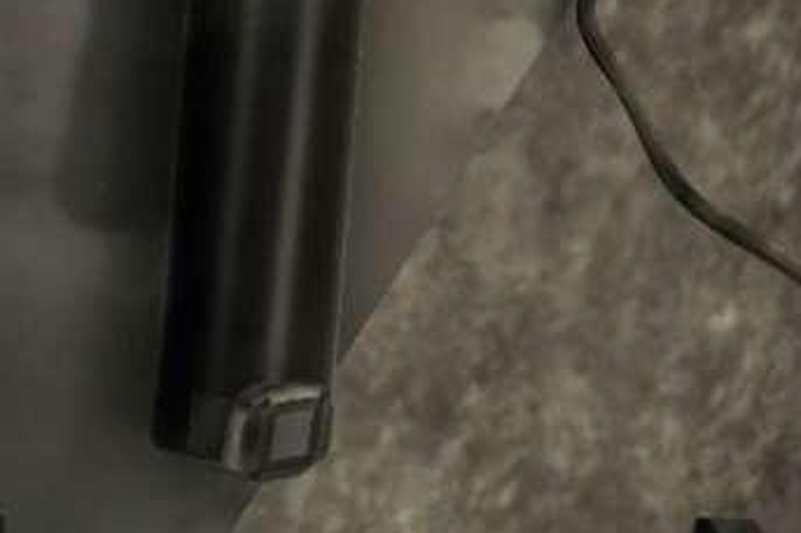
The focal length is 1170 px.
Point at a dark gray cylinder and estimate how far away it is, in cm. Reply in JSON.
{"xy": [265, 216], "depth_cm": 23.8}
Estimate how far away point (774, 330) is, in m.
1.25
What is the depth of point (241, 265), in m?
0.24
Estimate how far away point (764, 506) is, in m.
1.25
